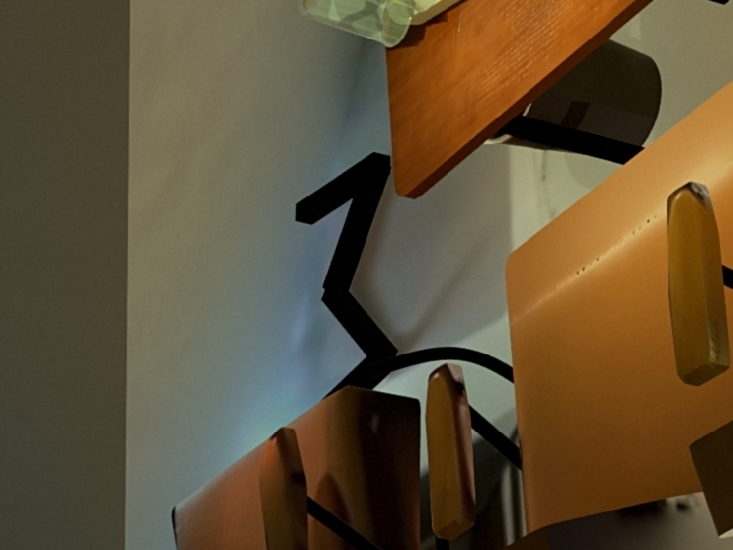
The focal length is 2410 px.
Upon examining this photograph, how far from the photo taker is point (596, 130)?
4069 mm

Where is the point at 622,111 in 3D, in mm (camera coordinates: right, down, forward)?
(434, -278, 4071)

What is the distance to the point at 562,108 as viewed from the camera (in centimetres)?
400.8

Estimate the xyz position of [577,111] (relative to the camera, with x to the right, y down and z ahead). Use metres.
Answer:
(0.353, -0.275, 4.024)

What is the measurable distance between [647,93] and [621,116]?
0.07 meters

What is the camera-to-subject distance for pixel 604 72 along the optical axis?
404.3cm

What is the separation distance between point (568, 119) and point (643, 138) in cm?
17.0

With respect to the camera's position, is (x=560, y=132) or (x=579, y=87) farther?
(x=579, y=87)

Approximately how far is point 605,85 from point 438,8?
0.57 metres

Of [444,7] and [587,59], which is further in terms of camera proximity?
[587,59]

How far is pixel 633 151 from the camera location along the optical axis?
372.8 centimetres

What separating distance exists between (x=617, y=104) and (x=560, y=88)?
0.415 ft

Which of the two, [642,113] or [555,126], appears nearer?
[555,126]

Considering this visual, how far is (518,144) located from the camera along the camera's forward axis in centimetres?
407.4

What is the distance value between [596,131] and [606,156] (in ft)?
1.20

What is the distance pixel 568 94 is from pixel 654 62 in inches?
8.90

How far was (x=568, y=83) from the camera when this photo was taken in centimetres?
399.8

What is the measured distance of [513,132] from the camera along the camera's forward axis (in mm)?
3630

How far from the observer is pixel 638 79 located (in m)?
4.09

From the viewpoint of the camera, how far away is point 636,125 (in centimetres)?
409.9

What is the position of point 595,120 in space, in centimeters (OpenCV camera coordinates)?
(38.6, -26.0, 405.4)
